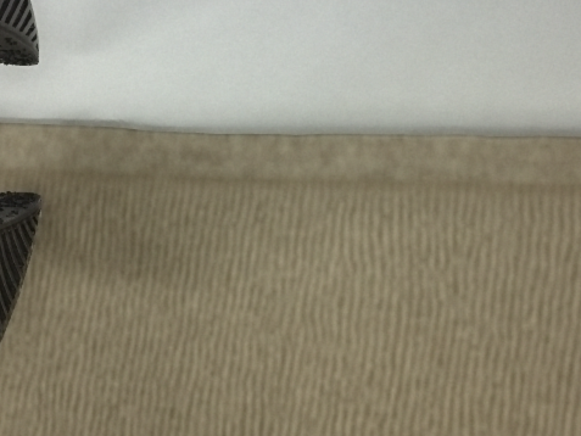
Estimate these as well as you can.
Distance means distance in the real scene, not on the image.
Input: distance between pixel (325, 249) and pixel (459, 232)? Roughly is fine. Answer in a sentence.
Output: A straight line from pixel (325, 249) to pixel (459, 232) would be 3 centimeters long.
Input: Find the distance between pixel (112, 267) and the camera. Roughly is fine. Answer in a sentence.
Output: In this image, the depth of pixel (112, 267) is roughly 20 centimeters.
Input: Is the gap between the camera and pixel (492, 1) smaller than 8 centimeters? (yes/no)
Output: no
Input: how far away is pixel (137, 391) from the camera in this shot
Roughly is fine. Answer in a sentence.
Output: The distance between the lens and pixel (137, 391) is 20 centimeters.
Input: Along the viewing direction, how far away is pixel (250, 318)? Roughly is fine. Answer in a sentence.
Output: In camera coordinates, pixel (250, 318) has a depth of 19 centimeters.
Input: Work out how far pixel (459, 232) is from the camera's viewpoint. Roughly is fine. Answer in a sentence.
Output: The estimated depth of pixel (459, 232) from the camera is 19 centimeters.
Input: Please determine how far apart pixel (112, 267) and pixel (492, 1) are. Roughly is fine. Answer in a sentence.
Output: The direct distance between pixel (112, 267) and pixel (492, 1) works out to 10 centimeters.
